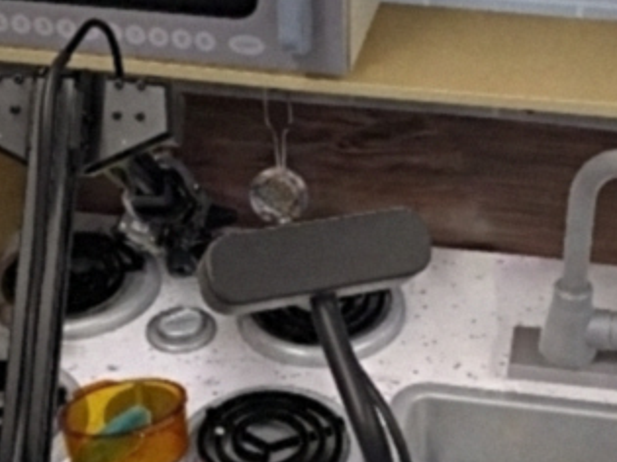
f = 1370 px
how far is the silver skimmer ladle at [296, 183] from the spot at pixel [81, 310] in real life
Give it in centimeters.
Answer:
19.4 cm.
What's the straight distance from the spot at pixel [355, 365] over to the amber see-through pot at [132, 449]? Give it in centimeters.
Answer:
42.3 cm.
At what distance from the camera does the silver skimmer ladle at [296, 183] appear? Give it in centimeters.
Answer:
110.1 cm.
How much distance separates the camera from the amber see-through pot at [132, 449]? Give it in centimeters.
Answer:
90.8 cm.
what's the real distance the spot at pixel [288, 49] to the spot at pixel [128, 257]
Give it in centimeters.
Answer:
32.5 cm.
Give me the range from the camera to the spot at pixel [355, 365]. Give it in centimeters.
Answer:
51.6 cm.
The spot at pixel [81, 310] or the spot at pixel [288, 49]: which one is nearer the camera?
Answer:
The spot at pixel [288, 49].
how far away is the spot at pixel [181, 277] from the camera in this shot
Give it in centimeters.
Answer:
113.5 cm.
